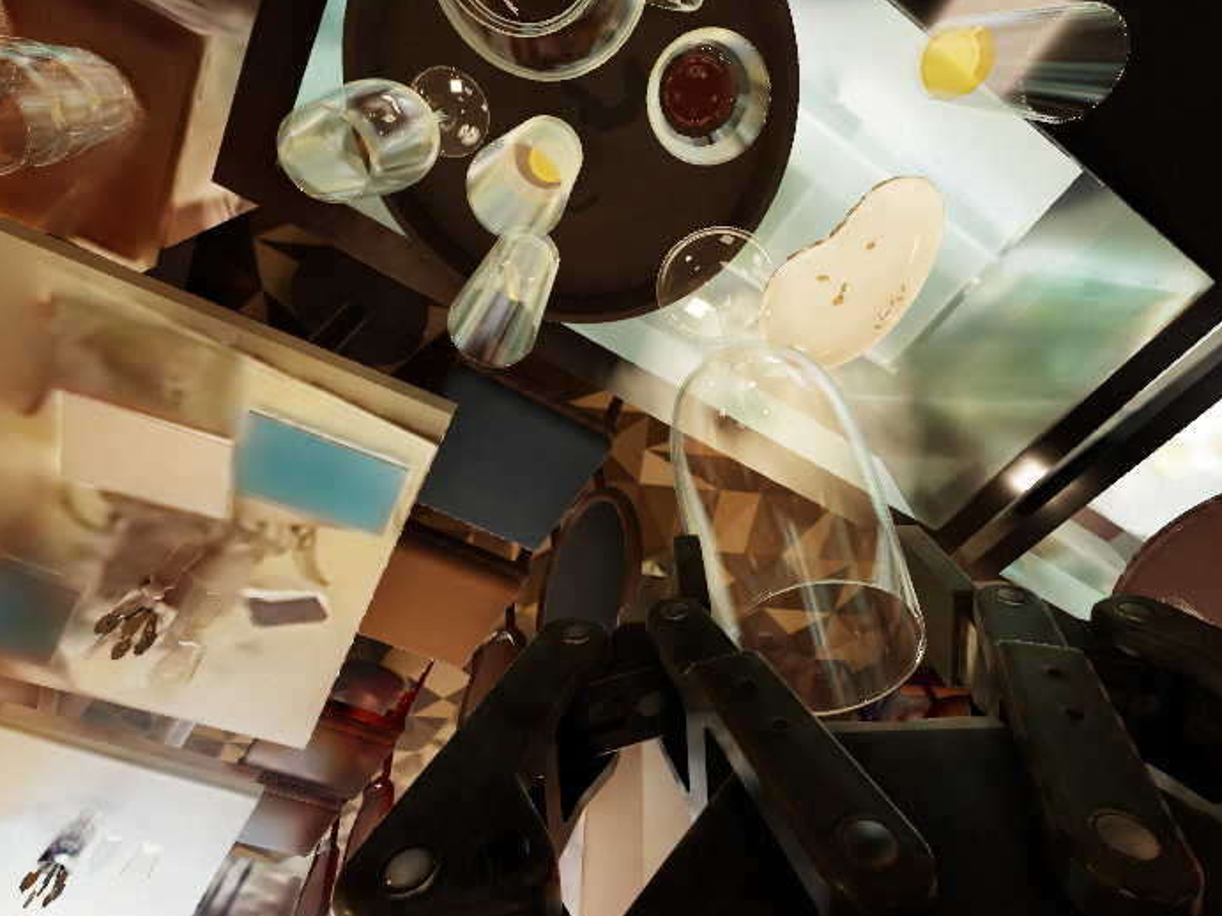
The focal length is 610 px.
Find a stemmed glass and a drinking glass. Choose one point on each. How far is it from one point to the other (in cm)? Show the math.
Stemmed glass: at (789, 476), depth ≈ 14.6 cm
Drinking glass: at (713, 105), depth ≈ 48.7 cm
Offset in the image plane ≈ 25.5 cm
Depth offset = 48.7 − 14.6 = 34.1 cm
Total distance = √(offset in the image plane² + depth offset²) = √(25.5² + 34.1²) = 42.6 cm
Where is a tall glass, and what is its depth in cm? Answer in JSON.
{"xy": [508, 202], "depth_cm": 44.1}
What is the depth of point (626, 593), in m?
1.249
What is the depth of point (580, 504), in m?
1.613
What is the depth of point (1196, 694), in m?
0.102
